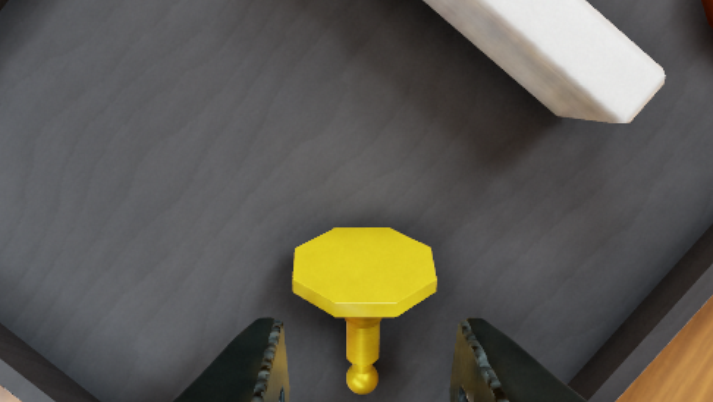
- 8.9 cm: is the octagonal disc peg at pixel 352,276 farther than that from the camera?
A: Yes
B: No
- A
- depth from camera for the spot at 68,332
A: 16.1 cm
B: 8.0 cm
- A
- How much distance separates the camera from the spot at 327,113?
A: 15.7 cm
B: 30.8 cm
- A
- Estimate the distance between the camera and the spot at 578,200.
A: 31.6 cm
B: 16.0 cm
- B
- Give me the range from the camera to the spot at 524,201.
A: 9.7 cm
B: 26.5 cm
C: 16.0 cm
D: 43.8 cm
- C
- I'd like to know the distance between the spot at 335,16 and the octagonal disc peg at pixel 352,276.
A: 7.9 cm
B: 2.8 cm
C: 4.7 cm
- C
- From the camera, how far is the spot at 187,311?
A: 7.9 cm
B: 16.1 cm
- B
